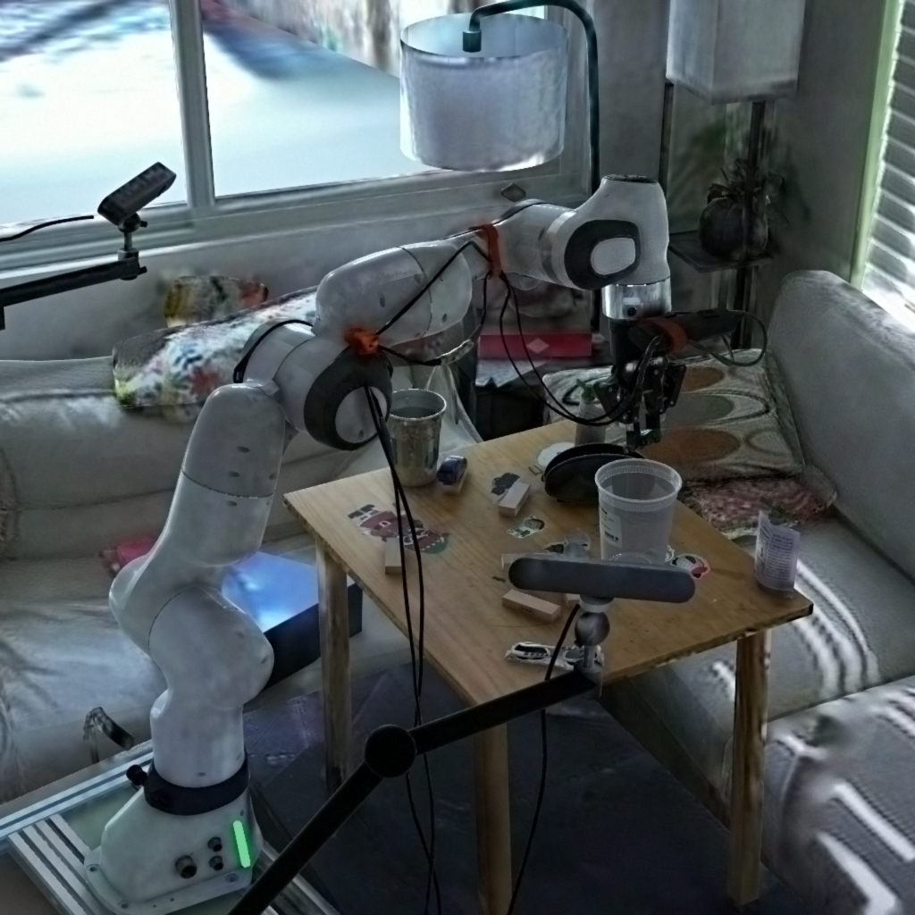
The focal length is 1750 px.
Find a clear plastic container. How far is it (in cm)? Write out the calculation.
Pixel: (650, 499)
Opposite edges: (598, 507), (673, 513)
Size in pixels = sqrt((673 - 598)^2 + (513 - 507)^2) = 75 px
Actual size ≈ 10.0 cm
Depth = focal length * actual size / size in pixels = 1750 * 10.0 / 75 = 233.3 cm
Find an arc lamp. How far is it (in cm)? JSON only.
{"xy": [476, 103], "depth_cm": 355.4}
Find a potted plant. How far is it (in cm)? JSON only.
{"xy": [713, 225], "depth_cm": 408.3}
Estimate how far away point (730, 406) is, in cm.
361.9
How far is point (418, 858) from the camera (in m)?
2.69
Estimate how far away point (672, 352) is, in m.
2.18
